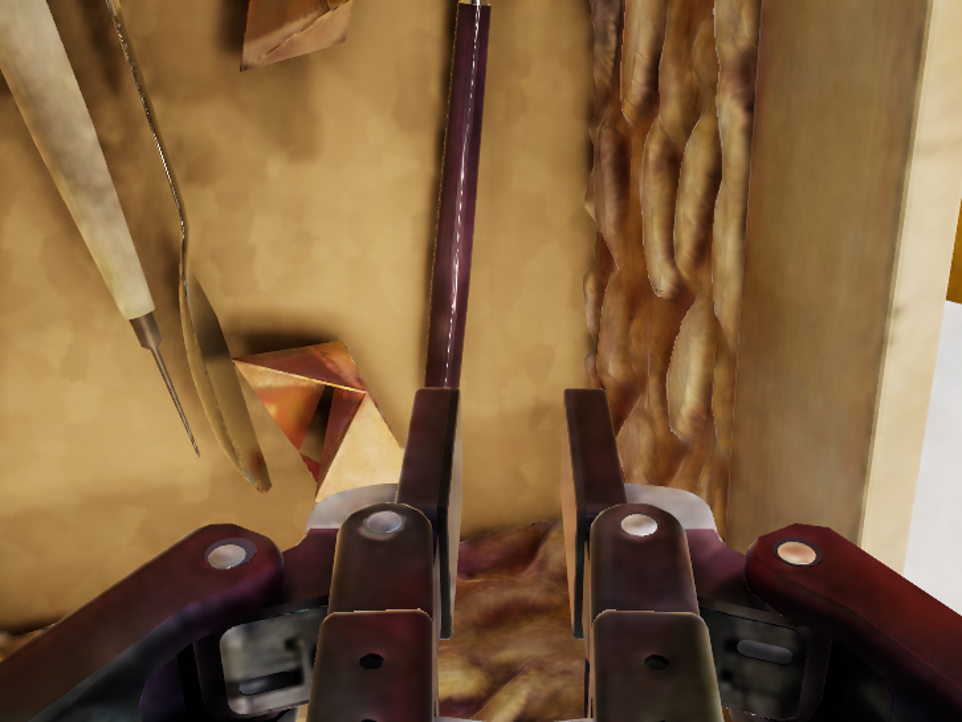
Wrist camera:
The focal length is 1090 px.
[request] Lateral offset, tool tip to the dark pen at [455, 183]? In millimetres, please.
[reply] My estimate is 12 mm to the left.
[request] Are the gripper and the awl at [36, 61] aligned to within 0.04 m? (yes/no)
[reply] no
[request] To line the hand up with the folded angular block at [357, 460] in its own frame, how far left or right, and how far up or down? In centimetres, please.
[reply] It's 3.5 cm to the left and 3.7 cm down in the gripper's frame.
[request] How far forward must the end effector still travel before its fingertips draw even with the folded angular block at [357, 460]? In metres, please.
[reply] About 0.056 m along the axis.
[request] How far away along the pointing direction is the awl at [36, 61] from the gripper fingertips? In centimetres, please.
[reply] About 4.5 cm.
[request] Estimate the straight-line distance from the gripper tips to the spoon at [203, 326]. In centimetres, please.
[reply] The spoon at [203, 326] is 9.4 cm away.
